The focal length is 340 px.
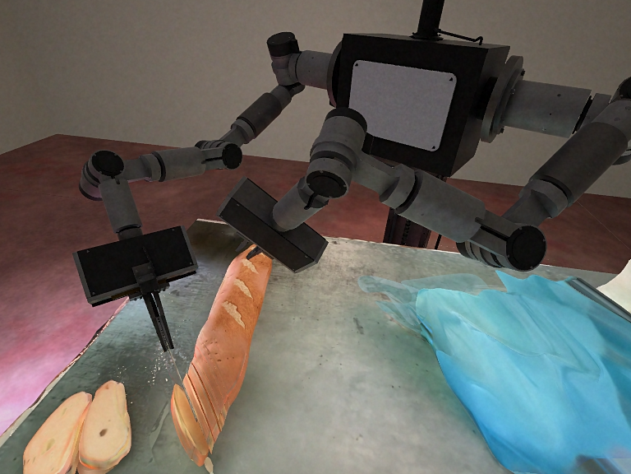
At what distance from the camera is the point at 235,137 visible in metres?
0.832

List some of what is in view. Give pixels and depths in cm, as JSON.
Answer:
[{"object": "long bread loaf", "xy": [233, 299], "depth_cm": 67.8}, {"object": "bread slice", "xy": [108, 402], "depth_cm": 53.1}]

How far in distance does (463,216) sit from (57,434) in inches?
24.81

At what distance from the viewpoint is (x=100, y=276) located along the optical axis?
50.0cm

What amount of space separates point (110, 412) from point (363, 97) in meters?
0.729

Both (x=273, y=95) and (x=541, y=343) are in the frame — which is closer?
(x=541, y=343)

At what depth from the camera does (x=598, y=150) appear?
466 millimetres

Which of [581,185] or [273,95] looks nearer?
[581,185]

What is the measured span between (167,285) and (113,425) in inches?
8.52

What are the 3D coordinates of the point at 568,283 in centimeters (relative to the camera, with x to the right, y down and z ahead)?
(43.1, 7.9, 57.7)

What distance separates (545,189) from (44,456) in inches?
30.66

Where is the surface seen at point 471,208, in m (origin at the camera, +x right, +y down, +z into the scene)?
(0.184, -0.033, 0.398)

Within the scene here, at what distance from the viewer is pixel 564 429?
1.545ft

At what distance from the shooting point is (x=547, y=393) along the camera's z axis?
0.491 meters

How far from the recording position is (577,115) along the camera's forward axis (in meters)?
0.559

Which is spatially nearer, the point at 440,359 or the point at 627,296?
the point at 440,359

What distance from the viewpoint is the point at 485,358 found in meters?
0.543

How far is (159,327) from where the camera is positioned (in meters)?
0.531
